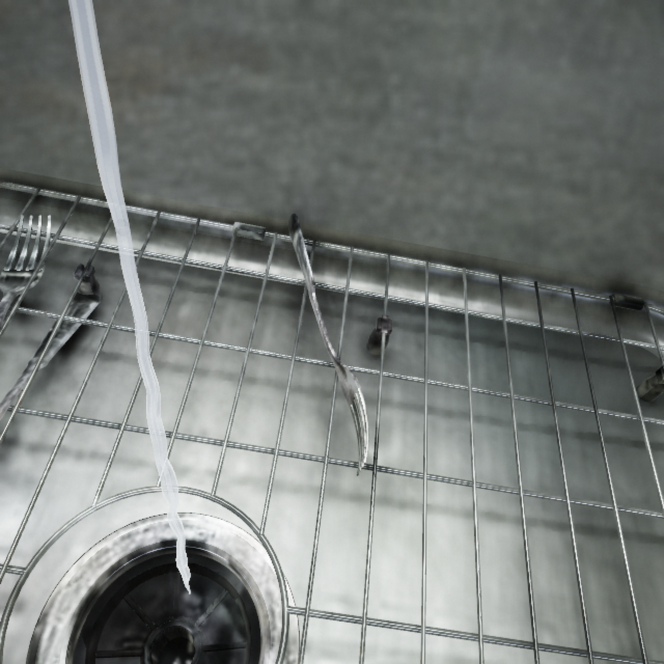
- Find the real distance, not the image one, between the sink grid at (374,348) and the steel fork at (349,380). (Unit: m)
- 0.058 m
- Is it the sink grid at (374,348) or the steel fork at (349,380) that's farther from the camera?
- The sink grid
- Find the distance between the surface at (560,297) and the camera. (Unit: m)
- 0.407 m
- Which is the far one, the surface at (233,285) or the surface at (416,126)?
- The surface at (233,285)
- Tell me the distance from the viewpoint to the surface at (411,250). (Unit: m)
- 0.394 m
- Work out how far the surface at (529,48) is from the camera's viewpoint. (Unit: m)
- 0.288 m
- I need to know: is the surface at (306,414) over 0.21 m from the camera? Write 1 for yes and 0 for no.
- 1
